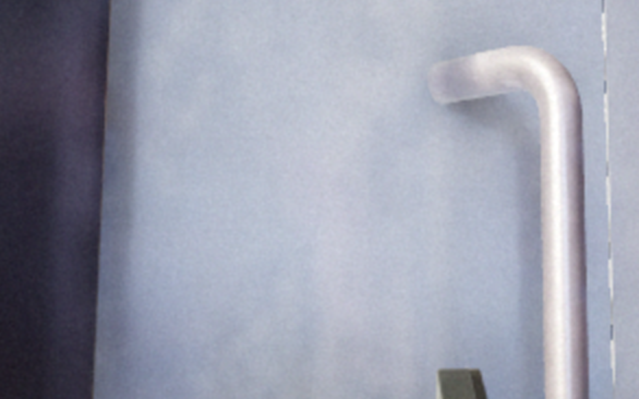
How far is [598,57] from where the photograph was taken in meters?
0.272

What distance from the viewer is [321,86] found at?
7.92 inches

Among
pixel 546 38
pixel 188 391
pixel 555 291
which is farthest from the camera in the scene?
pixel 546 38

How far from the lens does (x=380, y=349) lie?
206mm

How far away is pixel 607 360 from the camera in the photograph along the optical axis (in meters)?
0.263

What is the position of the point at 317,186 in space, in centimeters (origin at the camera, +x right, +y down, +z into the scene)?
(0.0, -0.2, 19.8)

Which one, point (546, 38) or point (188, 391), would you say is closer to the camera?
point (188, 391)

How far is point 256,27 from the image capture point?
19.1cm

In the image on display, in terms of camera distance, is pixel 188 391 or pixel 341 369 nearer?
pixel 188 391

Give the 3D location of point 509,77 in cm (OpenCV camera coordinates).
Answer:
(3.6, -2.3, 20.8)

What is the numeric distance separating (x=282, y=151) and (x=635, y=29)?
0.135 metres

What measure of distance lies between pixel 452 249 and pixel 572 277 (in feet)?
0.114

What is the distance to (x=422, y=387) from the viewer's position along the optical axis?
0.701 ft

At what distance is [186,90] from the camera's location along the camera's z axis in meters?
0.179

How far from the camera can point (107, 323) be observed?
0.165m

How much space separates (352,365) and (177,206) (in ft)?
0.154

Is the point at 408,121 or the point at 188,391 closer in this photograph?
the point at 188,391

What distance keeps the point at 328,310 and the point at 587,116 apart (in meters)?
0.102

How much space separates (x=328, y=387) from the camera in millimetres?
196

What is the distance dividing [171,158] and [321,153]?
0.109ft

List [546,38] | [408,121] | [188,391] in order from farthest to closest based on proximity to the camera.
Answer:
1. [546,38]
2. [408,121]
3. [188,391]

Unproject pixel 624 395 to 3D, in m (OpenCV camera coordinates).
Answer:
(0.074, 0.048, 0.267)

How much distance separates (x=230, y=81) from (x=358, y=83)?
32mm
